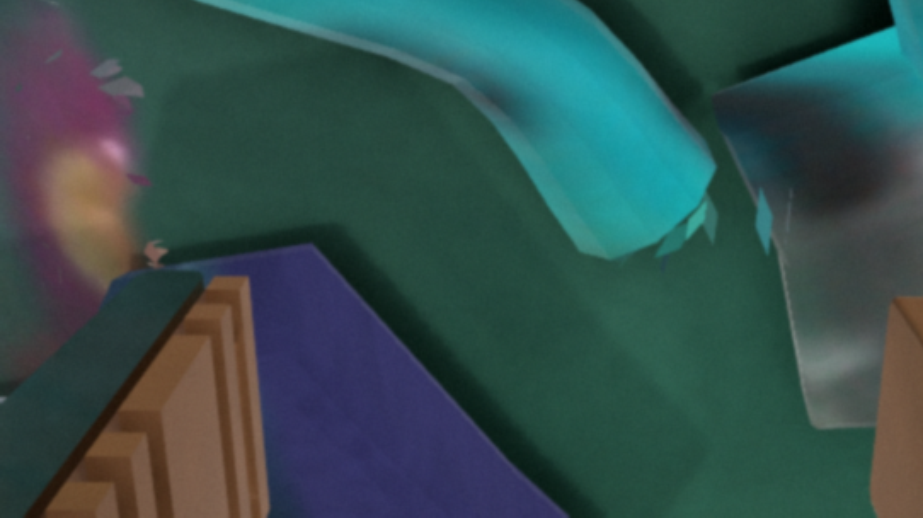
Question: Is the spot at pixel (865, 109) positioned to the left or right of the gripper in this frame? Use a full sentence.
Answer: For alignment with the spot at pixel (865, 109), the direction of travel is right.

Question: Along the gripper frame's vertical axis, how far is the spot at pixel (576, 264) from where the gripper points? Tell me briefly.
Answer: It's 1.6 cm down in the gripper's frame.

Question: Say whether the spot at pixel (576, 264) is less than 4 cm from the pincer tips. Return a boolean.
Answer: false

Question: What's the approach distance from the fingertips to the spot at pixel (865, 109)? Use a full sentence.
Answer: Along where the gripper points, the separation between its tips and the spot at pixel (865, 109) is 4.2 cm.

